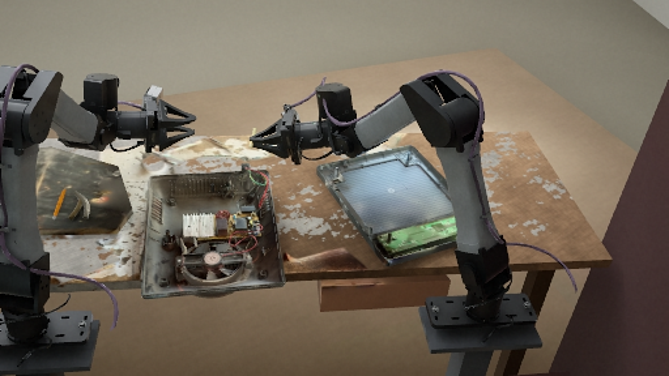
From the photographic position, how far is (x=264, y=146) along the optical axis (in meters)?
1.363

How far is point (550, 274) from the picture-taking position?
5.410 ft

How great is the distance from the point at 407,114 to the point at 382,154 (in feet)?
1.727

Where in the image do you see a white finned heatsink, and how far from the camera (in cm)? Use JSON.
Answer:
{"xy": [199, 230], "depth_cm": 136.9}

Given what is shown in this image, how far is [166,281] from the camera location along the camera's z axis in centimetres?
126.2

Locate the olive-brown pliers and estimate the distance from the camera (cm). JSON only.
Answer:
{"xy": [88, 209], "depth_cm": 140.3}

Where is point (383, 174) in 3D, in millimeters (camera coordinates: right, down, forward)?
(120, -34, 1610)

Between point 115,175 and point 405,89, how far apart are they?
0.771m

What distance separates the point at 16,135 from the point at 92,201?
19.32 inches

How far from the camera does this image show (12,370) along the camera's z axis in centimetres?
109.2

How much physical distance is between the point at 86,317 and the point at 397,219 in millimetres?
676

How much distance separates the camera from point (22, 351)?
1123mm

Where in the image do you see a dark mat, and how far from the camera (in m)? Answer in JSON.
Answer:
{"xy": [69, 167], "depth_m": 1.533}

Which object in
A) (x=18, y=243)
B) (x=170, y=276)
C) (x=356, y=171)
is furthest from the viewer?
(x=356, y=171)

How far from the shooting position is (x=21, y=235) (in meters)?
1.027

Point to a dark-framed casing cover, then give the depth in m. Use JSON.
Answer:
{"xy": [417, 205], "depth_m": 1.519}

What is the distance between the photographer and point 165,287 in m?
1.259

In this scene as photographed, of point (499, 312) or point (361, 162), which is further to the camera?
point (361, 162)

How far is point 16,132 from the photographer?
3.165 ft

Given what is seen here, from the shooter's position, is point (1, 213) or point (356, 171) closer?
point (1, 213)

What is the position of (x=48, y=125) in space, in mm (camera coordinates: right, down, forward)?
(-440, -96, 1015)
